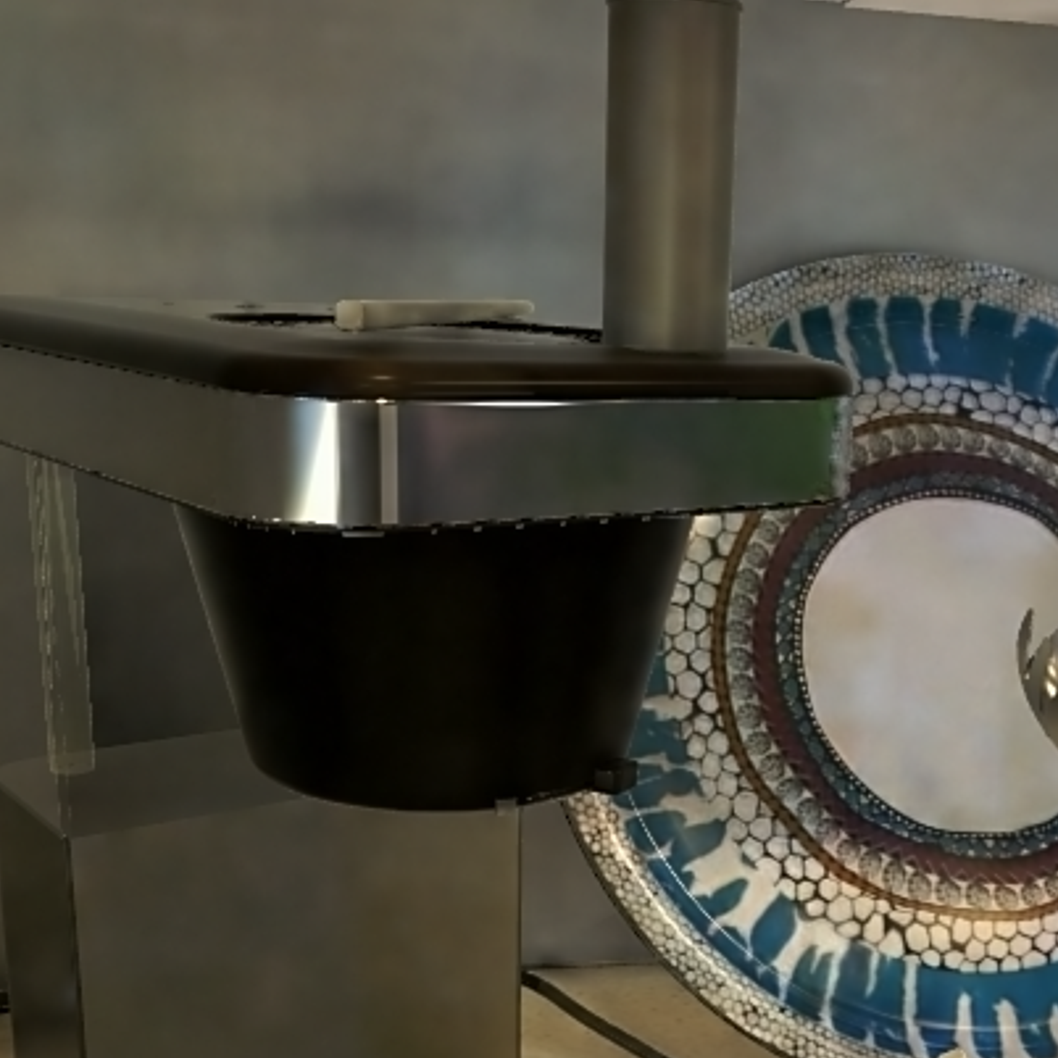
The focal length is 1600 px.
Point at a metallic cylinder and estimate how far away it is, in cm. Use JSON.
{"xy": [672, 175], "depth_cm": 37.3}
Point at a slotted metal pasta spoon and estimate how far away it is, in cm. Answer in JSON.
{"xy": [1051, 675], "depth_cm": 62.3}
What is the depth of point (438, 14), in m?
0.744
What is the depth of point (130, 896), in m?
0.493
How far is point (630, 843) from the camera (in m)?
0.714
